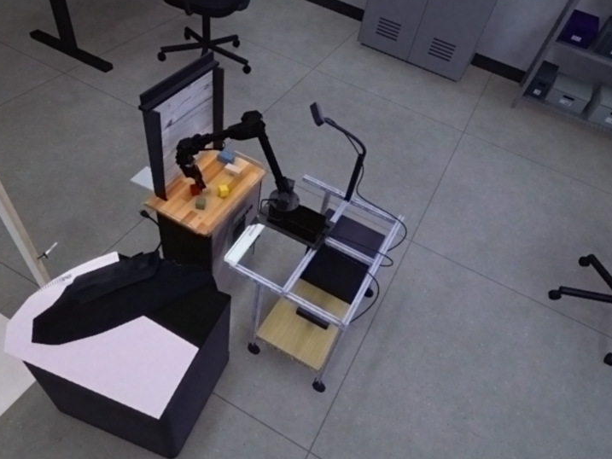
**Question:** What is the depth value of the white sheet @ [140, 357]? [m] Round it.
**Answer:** 1.2

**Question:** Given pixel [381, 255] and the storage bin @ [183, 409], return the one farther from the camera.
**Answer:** pixel [381, 255]

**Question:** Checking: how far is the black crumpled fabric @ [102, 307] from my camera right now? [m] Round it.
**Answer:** 1.2

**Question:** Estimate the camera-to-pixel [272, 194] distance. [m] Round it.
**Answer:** 1.5

